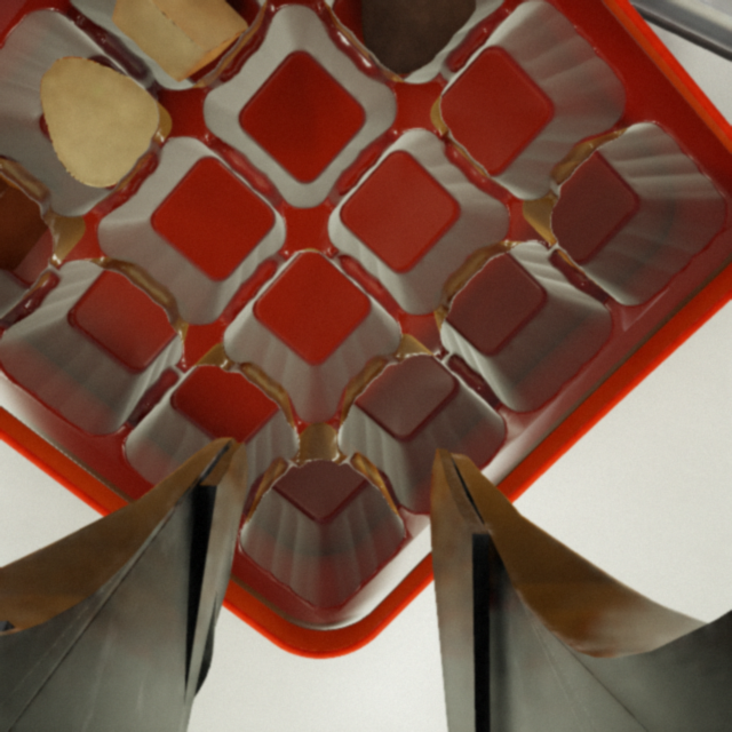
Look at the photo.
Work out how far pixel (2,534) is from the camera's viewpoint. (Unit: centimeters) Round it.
26 centimeters
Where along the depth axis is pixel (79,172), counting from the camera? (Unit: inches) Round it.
8 inches
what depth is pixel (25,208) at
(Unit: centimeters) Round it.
21 centimeters
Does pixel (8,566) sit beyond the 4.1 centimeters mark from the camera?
yes
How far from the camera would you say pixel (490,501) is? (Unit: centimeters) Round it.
11 centimeters
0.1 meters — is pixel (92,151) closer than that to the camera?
no
